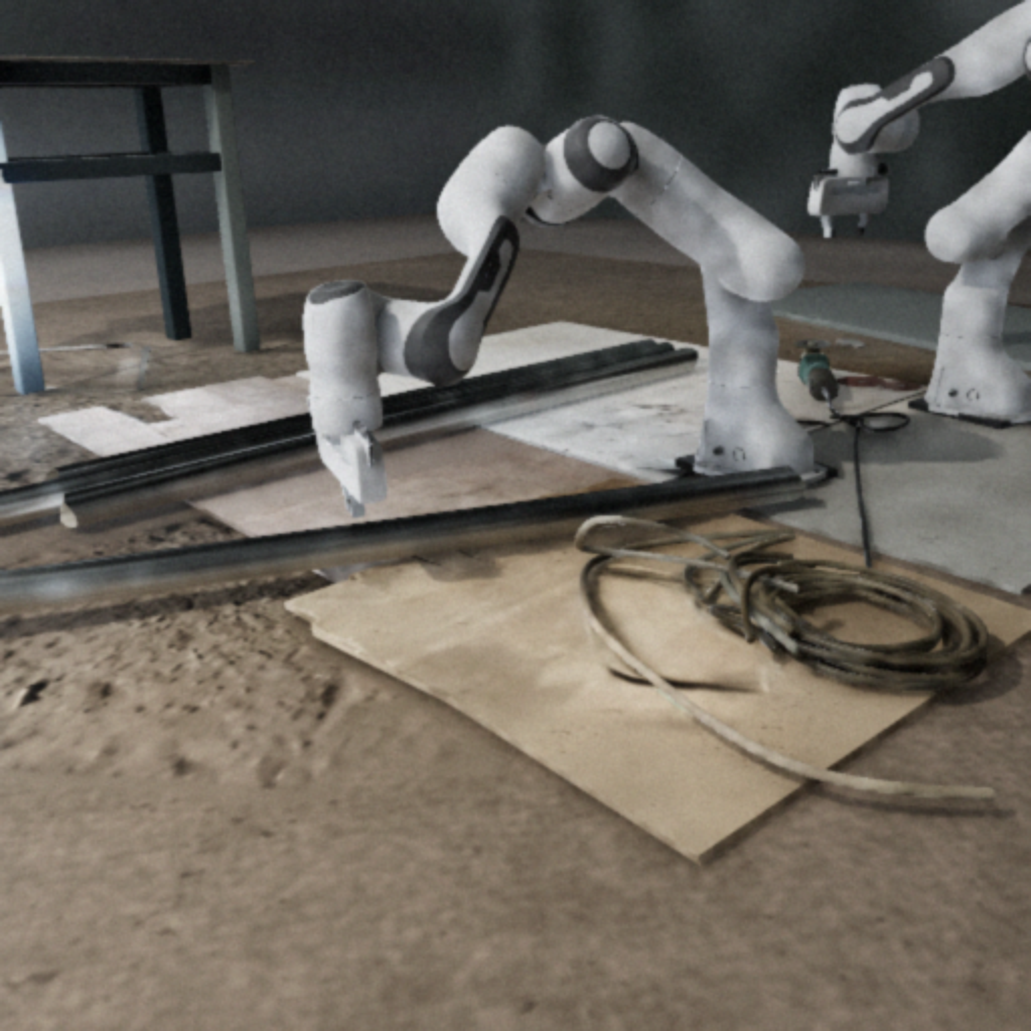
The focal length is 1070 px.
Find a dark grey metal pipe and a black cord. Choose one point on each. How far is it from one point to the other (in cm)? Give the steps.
Dark grey metal pipe: pixel (442, 530), depth ≈ 142.4 cm
Black cord: pixel (850, 419), depth ≈ 201.0 cm
Gap in the image plane ≈ 75.4 cm
Depth gap = 201.0 - 142.4 = 58.6 cm
Total distance = √(gap in the image plane² + depth gap²) = √(75.4² + 58.6²) = 95.5 cm
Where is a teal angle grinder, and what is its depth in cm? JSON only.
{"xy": [820, 371], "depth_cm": 220.6}
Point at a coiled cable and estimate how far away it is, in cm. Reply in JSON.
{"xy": [774, 615], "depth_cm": 116.2}
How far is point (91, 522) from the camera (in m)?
1.607
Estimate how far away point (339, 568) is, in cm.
143.4
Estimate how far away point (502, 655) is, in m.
1.181
